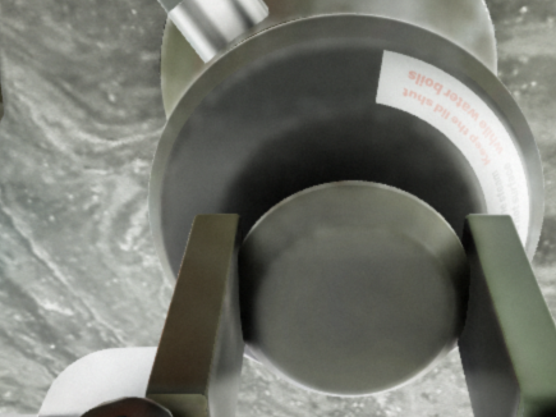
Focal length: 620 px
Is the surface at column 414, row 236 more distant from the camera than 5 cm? yes
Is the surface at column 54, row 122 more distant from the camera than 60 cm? no
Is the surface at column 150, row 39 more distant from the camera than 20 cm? yes
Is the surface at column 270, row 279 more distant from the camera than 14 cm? no
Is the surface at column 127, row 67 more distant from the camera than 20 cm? yes
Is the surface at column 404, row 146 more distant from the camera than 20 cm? no
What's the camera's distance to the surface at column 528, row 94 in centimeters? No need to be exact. 30 cm
